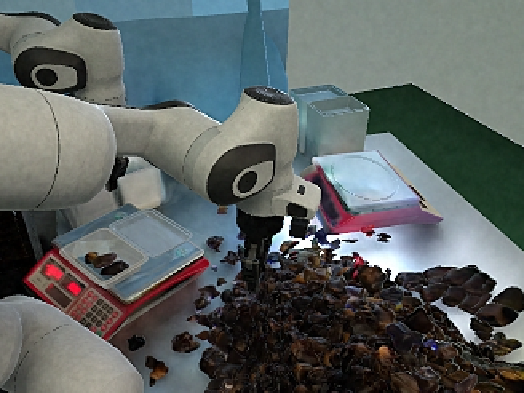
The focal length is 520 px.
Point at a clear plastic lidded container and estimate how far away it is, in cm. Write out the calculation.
Pixel: (144, 226)
Opposite edges: (80, 270), (175, 222)
Span in pixels = √((175 - 80)² + (270 - 222)²) = 106 px
Actual span ≈ 25.2 cm
Depth = focal length · actual span / span in pixels = 520 · 25.2 / 106 = 123.6 cm
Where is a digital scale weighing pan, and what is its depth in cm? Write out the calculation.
Pixel: (173, 259)
Opposite edges: (115, 295), (195, 244)
Span in pixels = √((195 - 115)² + (295 - 244)²) = 95 px
Actual span ≈ 21.9 cm
Depth = focal length · actual span / span in pixels = 520 · 21.9 / 95 = 119.9 cm
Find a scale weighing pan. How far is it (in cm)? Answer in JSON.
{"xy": [352, 173], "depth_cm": 154.4}
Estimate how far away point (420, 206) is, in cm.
148.0
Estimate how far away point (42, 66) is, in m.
0.85
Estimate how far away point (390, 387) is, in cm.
86.9
